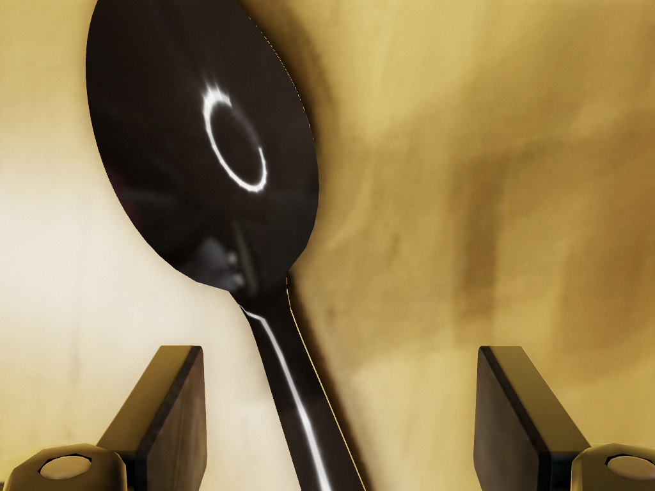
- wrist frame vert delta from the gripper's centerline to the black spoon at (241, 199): up by 32 millimetres
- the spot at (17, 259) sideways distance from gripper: left by 57 millimetres
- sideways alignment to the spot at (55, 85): left by 48 millimetres
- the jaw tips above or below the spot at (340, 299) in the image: below
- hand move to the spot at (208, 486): left by 25 millimetres, down by 24 millimetres, forward by 14 millimetres
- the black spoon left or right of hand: left
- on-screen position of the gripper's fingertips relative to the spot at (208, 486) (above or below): above
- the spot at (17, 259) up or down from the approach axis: up
